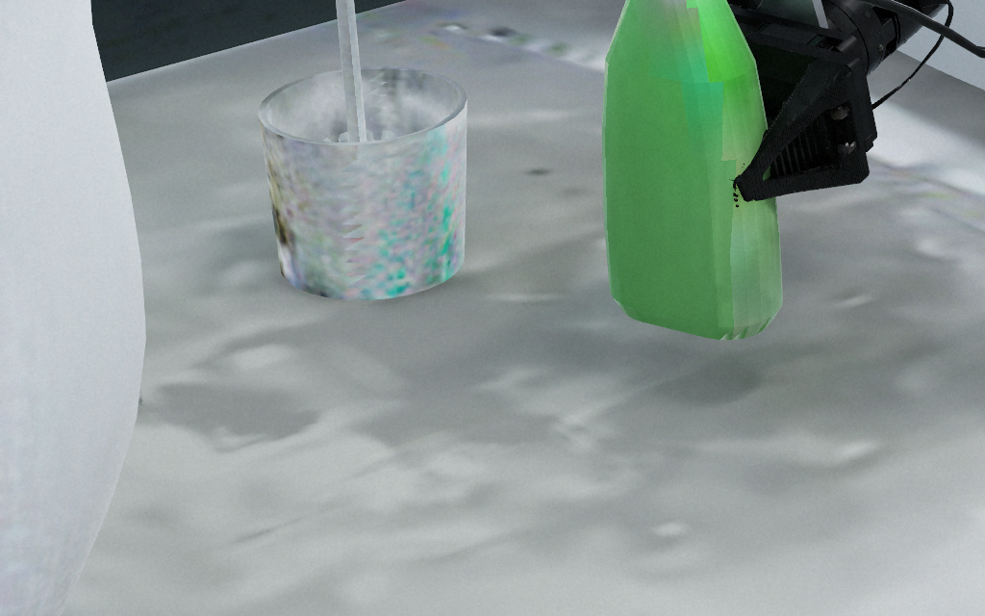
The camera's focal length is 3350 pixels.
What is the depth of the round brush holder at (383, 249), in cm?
184.4
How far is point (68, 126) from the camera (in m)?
1.318
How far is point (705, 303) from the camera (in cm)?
168.5
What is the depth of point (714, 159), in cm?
165.0
